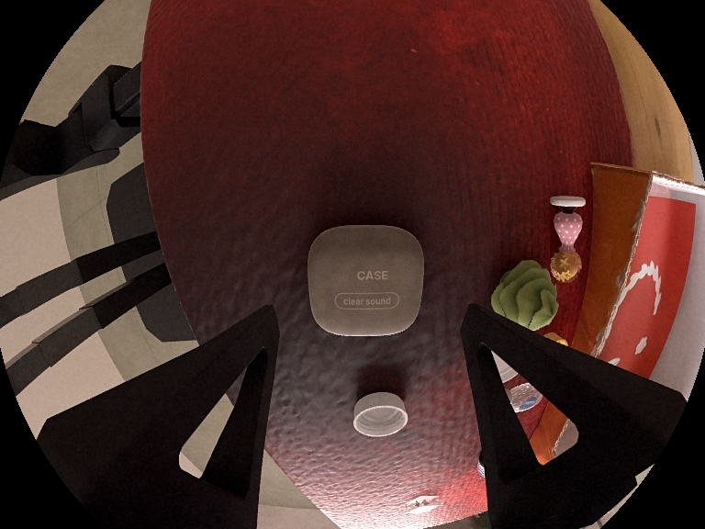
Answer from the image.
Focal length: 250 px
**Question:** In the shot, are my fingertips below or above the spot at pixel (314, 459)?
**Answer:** above

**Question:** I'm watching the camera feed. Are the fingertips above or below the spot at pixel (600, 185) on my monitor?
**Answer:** below

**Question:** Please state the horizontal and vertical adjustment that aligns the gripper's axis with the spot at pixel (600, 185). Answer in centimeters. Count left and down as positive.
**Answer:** (-15, -5)

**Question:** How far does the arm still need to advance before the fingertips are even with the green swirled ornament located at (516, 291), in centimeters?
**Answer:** 2

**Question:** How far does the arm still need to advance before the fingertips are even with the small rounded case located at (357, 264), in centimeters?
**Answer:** 2

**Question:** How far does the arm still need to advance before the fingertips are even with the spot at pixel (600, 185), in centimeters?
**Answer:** 4

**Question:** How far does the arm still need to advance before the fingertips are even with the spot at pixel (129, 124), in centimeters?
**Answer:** 20

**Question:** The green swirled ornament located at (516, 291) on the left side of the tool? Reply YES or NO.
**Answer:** NO

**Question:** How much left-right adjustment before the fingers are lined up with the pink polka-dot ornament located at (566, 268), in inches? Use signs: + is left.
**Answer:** -4

